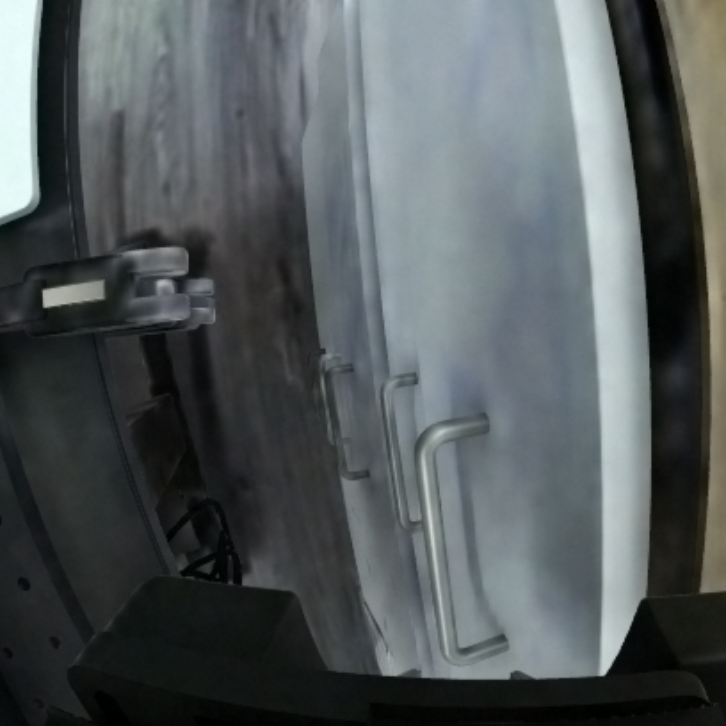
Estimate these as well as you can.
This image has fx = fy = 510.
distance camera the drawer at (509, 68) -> 134 mm
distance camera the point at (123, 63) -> 788 mm
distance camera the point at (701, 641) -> 34 mm
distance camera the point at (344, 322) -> 480 mm
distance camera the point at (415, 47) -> 205 mm
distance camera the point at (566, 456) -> 135 mm
